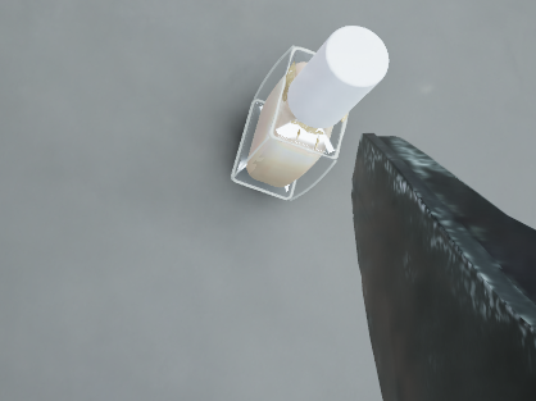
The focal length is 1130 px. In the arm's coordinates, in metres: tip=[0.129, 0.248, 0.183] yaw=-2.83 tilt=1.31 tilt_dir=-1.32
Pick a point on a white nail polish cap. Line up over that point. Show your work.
White nail polish cap: at (337, 81)
Going straight down, the gripper lands at: (15, 332)
Error right in the picture ≈ 0.066 m
Error up in the picture ≈ 0.045 m
Picture right, in the arm's axes = (cos(yaw), sin(yaw)) = (cos(-2.83), sin(-2.83)) = (-0.952, -0.307)
Picture up, in the arm's axes = (-sin(yaw), cos(yaw)) = (0.307, -0.952)
Move = error right × picture right + error up × picture up = 0.066 × (-0.952, -0.307) + 0.045 × (0.307, -0.952) = (-0.049, -0.063) m
Goal = tip + move = (0.129, 0.248) + (-0.049, -0.063) = (0.080, 0.185) m
Distance to move = √((-0.049)² + (-0.063)²) = 0.080 m
Lined up before moving (within 0.02 m)? 0.080 ≥ 0.02, so no
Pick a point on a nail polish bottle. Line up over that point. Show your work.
Nail polish bottle: at (272, 151)
Going straight down, the gripper lands at: (15, 332)
Error right in the picture ≈ 0.060 m
Error up in the picture ≈ 0.040 m
Picture right, in the arm's axes = (cos(yaw), sin(yaw)) = (cos(-2.83), sin(-2.83)) = (-0.952, -0.307)
Picture up, in the arm's axes = (-sin(yaw), cos(yaw)) = (0.307, -0.952)
Move = error right × picture right + error up × picture up = 0.060 × (-0.952, -0.307) + 0.040 × (0.307, -0.952) = (-0.045, -0.056) m
Goal = tip + move = (0.129, 0.248) + (-0.045, -0.056) = (0.084, 0.192) m
Distance to move = √((-0.045)² + (-0.056)²) = 0.072 m
Lined up before moving (within 0.02 m)? 0.072 ≥ 0.02, so no
